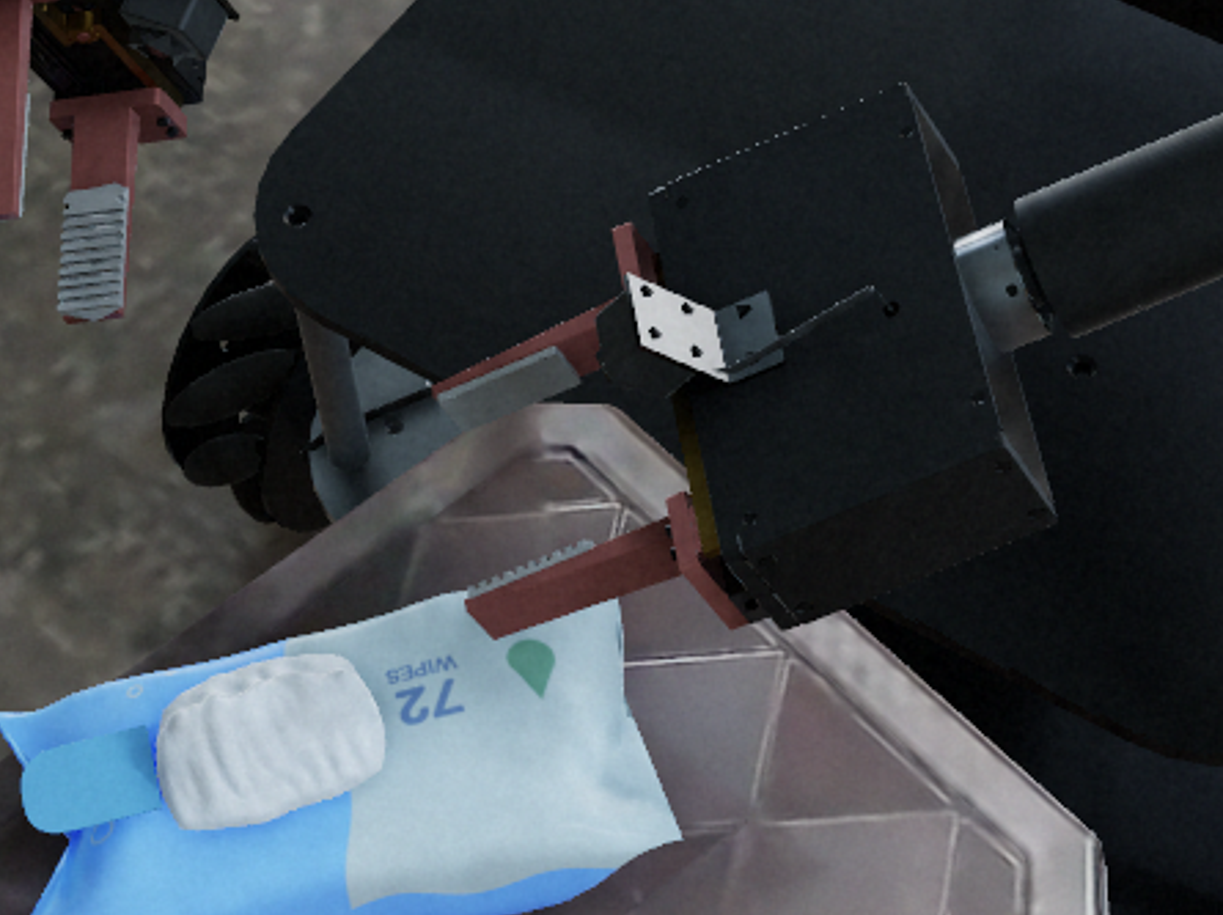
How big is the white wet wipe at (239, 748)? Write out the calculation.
Real size ≈ 7.1 cm
Endpoints: (156, 776), (374, 703)
Size in the image = sqrt((374 - 156)^2 + (776 - 703)^2) = 230 px
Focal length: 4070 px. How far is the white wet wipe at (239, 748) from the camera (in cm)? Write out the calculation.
Depth = focal length * real size / size in the image = 4070 * 7.1 / 230 = 125.6 cm
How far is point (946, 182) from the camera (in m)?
1.216
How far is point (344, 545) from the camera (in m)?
1.400
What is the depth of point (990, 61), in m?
1.819
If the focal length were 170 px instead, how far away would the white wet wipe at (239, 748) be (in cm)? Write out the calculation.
Depth = focal length * real size / size in the image = 170 * 7.1 / 230 = 5.2 cm
